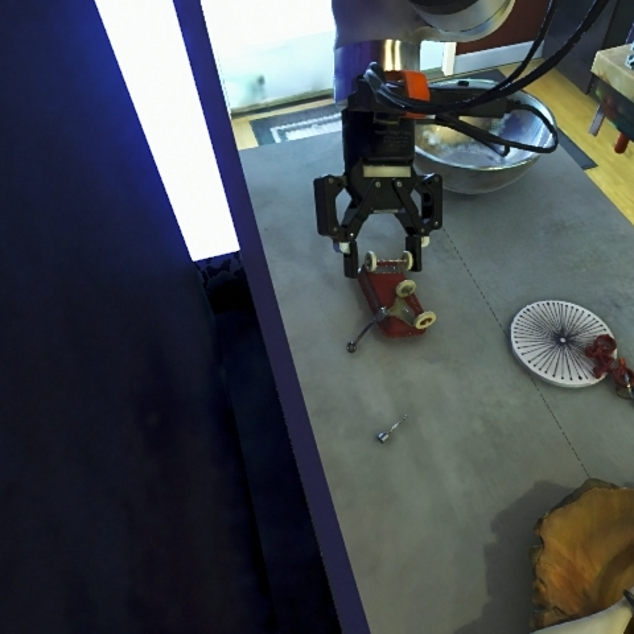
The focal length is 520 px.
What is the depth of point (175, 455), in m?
0.548
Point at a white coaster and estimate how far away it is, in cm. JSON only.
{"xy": [554, 341], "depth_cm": 52.7}
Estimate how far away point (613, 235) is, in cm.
62.8
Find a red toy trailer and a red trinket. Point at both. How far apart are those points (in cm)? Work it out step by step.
Red toy trailer: pixel (408, 318), depth ≈ 52.3 cm
Red trinket: pixel (626, 388), depth ≈ 49.7 cm
Offset in the image plane ≈ 21.5 cm
Depth offset = 52.3 - 49.7 = 2.6 cm
Total distance = √(offset in the image plane² + depth offset²) = √(21.5² + 2.6²) = 21.7 cm
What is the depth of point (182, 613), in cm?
42.5
